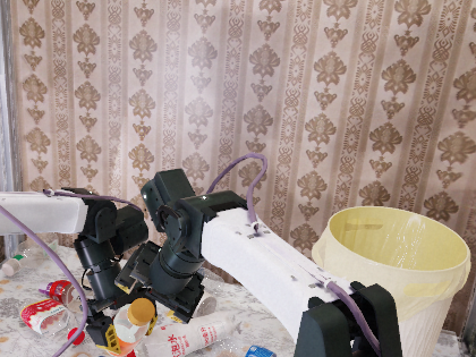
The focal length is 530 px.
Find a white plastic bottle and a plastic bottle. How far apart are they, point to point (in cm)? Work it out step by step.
White plastic bottle: at (203, 333), depth ≈ 109.3 cm
Plastic bottle: at (59, 326), depth ≈ 107.1 cm
Gap in the image plane ≈ 29.0 cm
Depth gap = 109.3 - 107.1 = 2.2 cm
Straight-line distance = √(gap in the image plane² + depth gap²) = √(29.0² + 2.2²) = 29.1 cm
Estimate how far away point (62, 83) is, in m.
1.298
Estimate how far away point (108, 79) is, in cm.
126.5
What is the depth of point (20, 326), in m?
1.134
